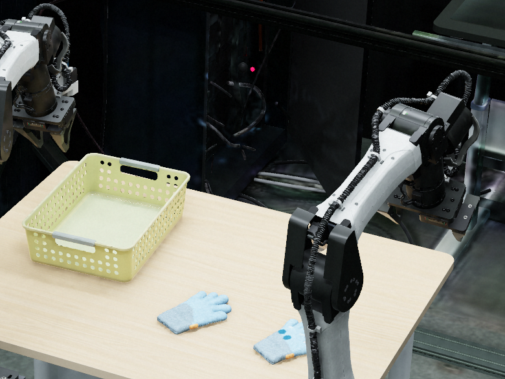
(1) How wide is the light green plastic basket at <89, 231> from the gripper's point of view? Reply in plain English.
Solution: Close to 0.24 m.
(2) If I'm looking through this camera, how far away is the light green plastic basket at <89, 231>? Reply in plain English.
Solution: Around 3.14 m.
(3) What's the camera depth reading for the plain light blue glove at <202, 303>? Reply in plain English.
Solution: The plain light blue glove at <202, 303> sits about 2.93 m away.
